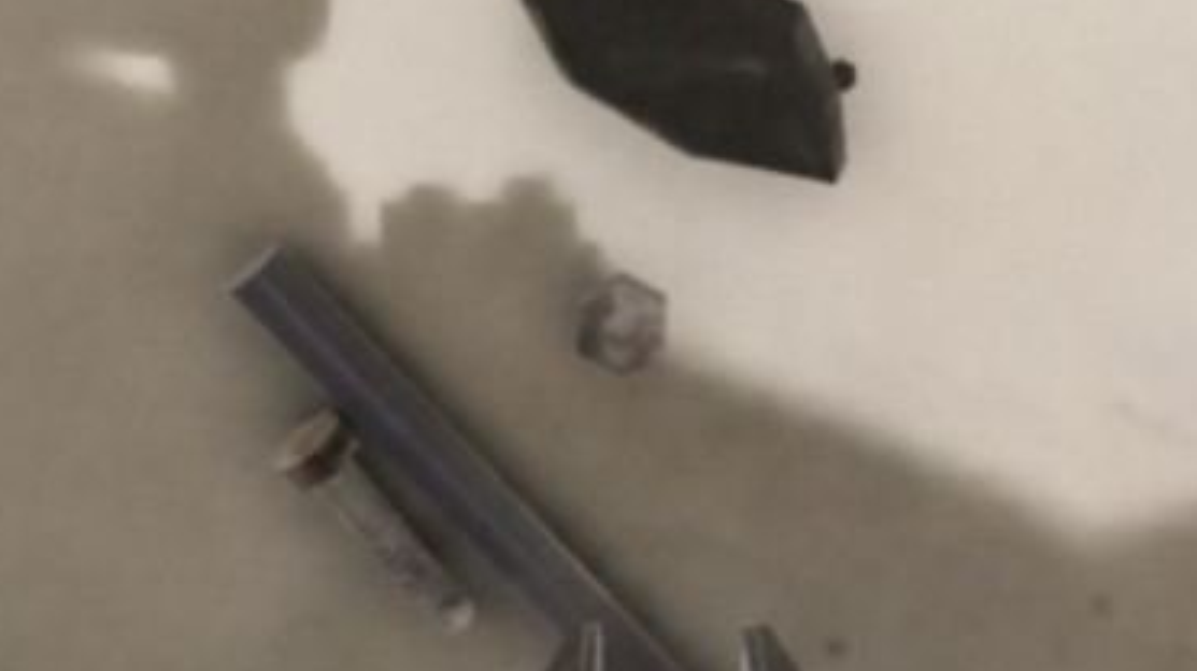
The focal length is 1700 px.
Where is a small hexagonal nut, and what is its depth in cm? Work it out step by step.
Pixel: (592, 340)
Endpoints: (622, 271), (622, 374)
Span in the image = 374 - 271 = 103 px
Actual span: about 1.3 cm
Depth = focal length * actual span / span in the image = 1700 * 1.3 / 103 = 21.5 cm
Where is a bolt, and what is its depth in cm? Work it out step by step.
Pixel: (324, 462)
Endpoints: (293, 430), (474, 611)
Span in the image = sqrt((474 - 293)^2 + (611 - 430)^2) = 256 px
Actual span: about 3.4 cm
Depth = focal length * actual span / span in the image = 1700 * 3.4 / 256 = 22.6 cm
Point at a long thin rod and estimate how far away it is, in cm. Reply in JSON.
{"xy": [550, 591], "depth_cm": 21.6}
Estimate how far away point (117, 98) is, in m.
0.200
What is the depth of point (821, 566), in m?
0.225
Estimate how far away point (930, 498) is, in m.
0.221
